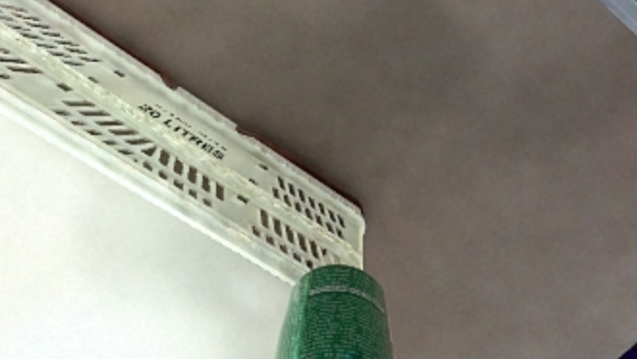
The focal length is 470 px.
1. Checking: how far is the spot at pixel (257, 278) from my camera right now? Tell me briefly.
Roughly 0.295 meters from the viewpoint.
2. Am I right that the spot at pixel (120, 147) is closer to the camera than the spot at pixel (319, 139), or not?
Yes.
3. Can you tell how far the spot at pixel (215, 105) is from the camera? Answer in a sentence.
It's about 0.477 meters away.
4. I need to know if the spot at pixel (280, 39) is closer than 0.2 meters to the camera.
No.
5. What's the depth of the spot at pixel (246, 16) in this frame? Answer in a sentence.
The camera is 0.450 meters from the spot at pixel (246, 16).
